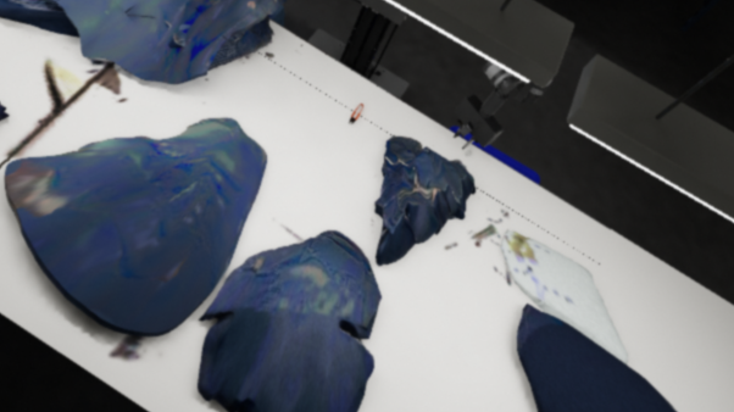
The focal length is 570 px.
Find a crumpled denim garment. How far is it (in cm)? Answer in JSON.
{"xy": [426, 182], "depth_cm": 178.1}
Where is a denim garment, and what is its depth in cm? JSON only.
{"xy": [276, 390], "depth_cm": 139.7}
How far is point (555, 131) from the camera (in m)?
3.43
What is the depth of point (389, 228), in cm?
165.9
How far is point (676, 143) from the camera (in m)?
0.86
